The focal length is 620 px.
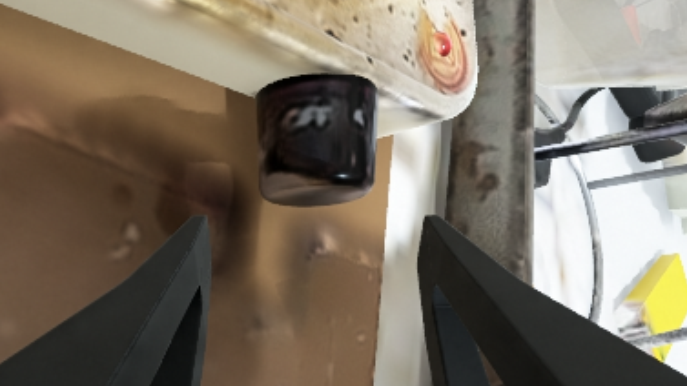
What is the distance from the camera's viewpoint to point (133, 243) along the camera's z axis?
0.140 metres

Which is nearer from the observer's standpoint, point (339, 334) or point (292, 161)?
point (292, 161)

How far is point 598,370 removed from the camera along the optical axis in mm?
72

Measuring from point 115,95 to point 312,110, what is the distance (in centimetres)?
4.7

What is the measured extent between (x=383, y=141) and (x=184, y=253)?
5.16 inches

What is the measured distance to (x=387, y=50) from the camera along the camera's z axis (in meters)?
0.168

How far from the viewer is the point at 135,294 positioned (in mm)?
86

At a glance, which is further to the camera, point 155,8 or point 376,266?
point 376,266

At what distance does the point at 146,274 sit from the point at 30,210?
47 mm

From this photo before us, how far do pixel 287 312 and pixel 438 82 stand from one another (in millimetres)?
80

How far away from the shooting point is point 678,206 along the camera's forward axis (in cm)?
47.0

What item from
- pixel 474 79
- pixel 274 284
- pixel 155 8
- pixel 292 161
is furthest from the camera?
pixel 474 79

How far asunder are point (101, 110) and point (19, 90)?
0.019 meters

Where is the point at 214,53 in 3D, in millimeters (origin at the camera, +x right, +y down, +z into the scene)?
(-30, -32, 141)

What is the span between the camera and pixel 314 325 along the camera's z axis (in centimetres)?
17.9

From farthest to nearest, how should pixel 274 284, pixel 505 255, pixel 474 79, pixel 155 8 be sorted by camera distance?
pixel 505 255, pixel 474 79, pixel 274 284, pixel 155 8

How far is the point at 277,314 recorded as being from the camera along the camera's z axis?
17.0 cm

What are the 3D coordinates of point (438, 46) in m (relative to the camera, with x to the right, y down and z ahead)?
(0.027, -0.044, 0.186)

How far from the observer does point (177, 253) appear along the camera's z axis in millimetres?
102

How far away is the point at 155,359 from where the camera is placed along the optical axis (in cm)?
8.4

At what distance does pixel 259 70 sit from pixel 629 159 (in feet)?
1.144

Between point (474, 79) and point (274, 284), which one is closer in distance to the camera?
point (274, 284)

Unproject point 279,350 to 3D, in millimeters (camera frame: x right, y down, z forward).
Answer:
(-18, 43, 168)
